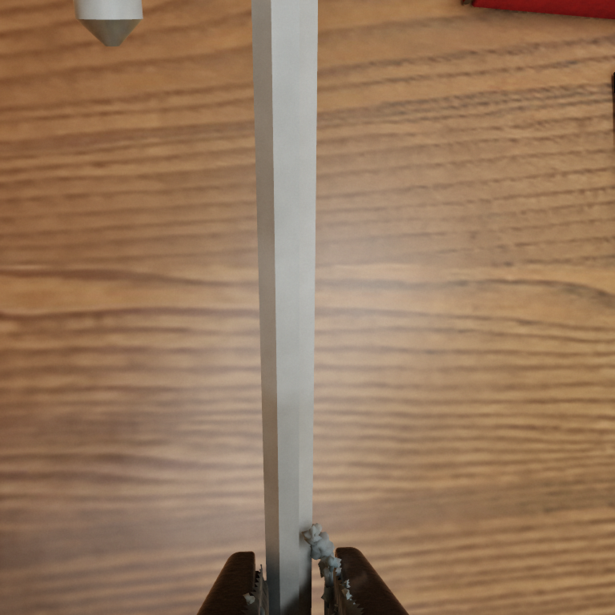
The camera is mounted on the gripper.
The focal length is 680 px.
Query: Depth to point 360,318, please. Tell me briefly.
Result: Depth: 9 in.
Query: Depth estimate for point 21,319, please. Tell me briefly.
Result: Roughly 8 in.
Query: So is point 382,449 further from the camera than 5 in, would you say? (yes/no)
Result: yes
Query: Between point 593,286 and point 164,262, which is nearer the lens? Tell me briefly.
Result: Point 164,262, it seems.
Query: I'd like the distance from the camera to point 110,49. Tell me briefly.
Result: Close to 9 in.
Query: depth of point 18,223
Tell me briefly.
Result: About 8 in.
